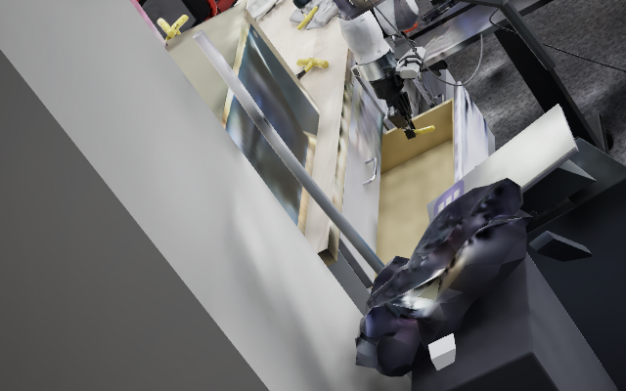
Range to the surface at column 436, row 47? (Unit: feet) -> That's 15.2 feet.
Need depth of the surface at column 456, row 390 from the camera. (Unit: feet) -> That's 11.1 feet.
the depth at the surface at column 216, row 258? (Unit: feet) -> Somewhere near 11.0 feet.
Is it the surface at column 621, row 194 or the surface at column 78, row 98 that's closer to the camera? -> Going with the surface at column 78, row 98.
